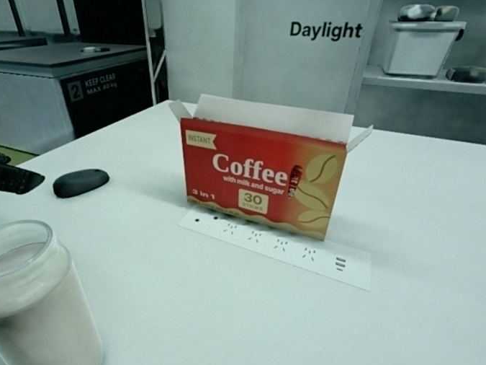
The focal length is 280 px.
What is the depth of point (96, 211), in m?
0.50
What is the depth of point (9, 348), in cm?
20.1
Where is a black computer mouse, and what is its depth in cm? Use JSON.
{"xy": [62, 187], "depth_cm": 52.6}
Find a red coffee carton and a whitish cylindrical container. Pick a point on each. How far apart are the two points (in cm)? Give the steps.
Red coffee carton: pixel (255, 160), depth ≈ 41.2 cm
Whitish cylindrical container: pixel (27, 275), depth ≈ 18.7 cm
Difference across the image ≈ 20.9 cm
Depth difference = 41.2 − 18.7 = 22.5 cm
Total distance = √(difference across the image² + depth difference²) = √(20.9² + 22.5²) = 30.7 cm
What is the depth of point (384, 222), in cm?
47.0
